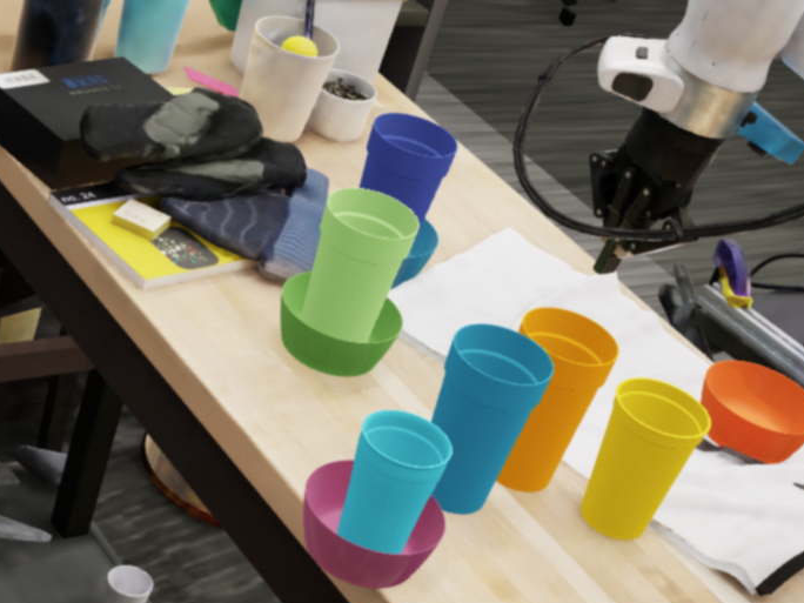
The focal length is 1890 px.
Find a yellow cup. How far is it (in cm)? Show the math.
Position in the image: (628, 501)
Edge pixels: (588, 524), (676, 387)
Apparent size = √((676 - 588)² + (524 - 387)²) = 163 px
Actual size ≈ 14.4 cm
Distance from the camera = focal length · actual size / apparent size = 1890 · 14.4 / 163 = 167.0 cm
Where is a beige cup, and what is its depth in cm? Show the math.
Position in the image: (273, 64)
Edge pixels: (250, 50), (323, 83)
Apparent size = √((323 - 250)² + (83 - 50)²) = 80 px
Actual size ≈ 9.0 cm
Distance from the camera = focal length · actual size / apparent size = 1890 · 9.0 / 80 = 212.6 cm
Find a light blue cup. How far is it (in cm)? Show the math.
Position in the image: (392, 483)
Edge pixels: (353, 463), (427, 500)
Apparent size = √((427 - 353)² + (500 - 463)²) = 83 px
Actual size ≈ 6.6 cm
Distance from the camera = focal length · actual size / apparent size = 1890 · 6.6 / 83 = 150.3 cm
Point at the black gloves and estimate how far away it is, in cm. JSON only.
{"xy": [194, 159], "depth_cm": 196.3}
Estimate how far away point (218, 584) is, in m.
3.112
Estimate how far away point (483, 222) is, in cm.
213.1
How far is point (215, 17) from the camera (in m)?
2.417
